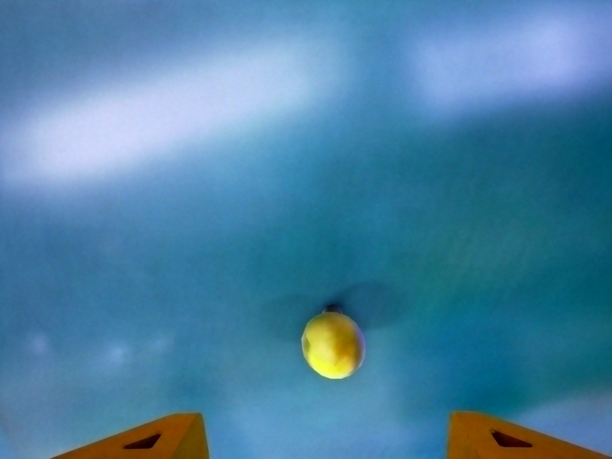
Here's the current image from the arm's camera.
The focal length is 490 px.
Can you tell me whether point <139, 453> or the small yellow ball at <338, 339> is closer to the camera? point <139, 453>
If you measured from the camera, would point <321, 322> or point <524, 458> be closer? point <524, 458>
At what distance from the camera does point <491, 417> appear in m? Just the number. 0.080
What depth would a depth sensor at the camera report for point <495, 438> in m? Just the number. 0.076
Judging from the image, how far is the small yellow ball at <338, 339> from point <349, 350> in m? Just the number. 0.005
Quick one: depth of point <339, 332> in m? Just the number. 0.152
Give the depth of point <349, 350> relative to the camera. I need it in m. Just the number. 0.150
